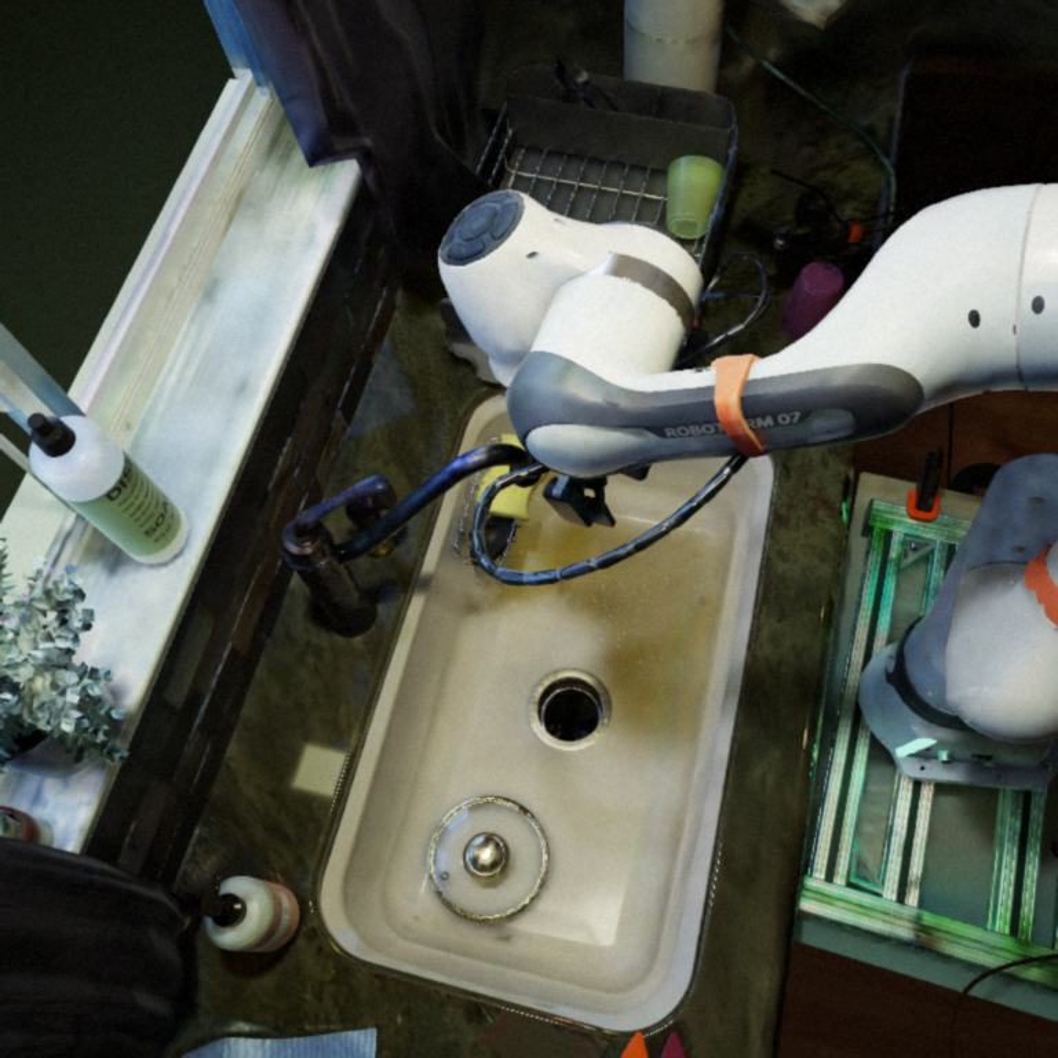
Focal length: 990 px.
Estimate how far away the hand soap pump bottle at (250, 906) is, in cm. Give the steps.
Real size ≈ 7.1 cm
Edges: (250, 877), (250, 951)
Size in the image = 951 - 877 = 74 px
Depth = focal length * real size / size in the image = 990 * 7.1 / 74 = 95.0 cm
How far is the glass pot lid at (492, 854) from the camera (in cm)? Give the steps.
Real size ≈ 15.5 cm
Edges: (443, 904), (533, 814)
Size in the image = sqrt((533 - 443)^2 + (904 - 814)^2) = 127 px
Depth = focal length * real size / size in the image = 990 * 15.5 / 127 = 120.8 cm
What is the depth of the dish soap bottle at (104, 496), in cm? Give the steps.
Real size ≈ 6.2 cm
Edges: (84, 517), (136, 464)
Size in the image = sqrt((136 - 84)^2 + (517 - 464)^2) = 74 px
Depth = focal length * real size / size in the image = 990 * 6.2 / 74 = 82.9 cm
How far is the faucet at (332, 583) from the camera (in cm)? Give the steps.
Real size ≈ 4.9 cm
Edges: (314, 596), (352, 571)
Size in the image = sqrt((352 - 314)^2 + (596 - 571)^2) = 45 px
Depth = focal length * real size / size in the image = 990 * 4.9 / 45 = 107.8 cm
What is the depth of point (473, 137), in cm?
143.0
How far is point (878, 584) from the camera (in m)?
1.214
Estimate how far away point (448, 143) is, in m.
1.322
